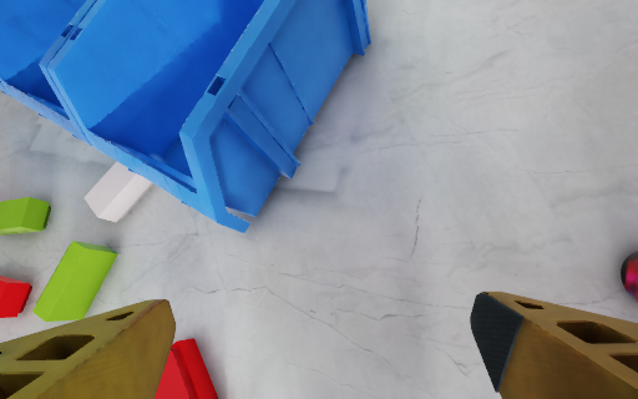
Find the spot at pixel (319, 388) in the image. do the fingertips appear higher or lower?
higher
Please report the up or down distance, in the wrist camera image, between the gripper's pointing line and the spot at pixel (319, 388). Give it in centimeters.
down 13.0
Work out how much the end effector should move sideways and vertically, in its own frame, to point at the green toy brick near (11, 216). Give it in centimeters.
left 31.1; down 7.5
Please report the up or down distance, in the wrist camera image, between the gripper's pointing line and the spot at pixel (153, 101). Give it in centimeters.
up 3.5
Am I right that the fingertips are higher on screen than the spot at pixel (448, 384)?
yes
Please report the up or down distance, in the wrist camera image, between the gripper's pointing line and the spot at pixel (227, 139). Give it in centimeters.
up 2.6
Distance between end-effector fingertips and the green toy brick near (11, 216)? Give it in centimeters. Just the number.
38.0
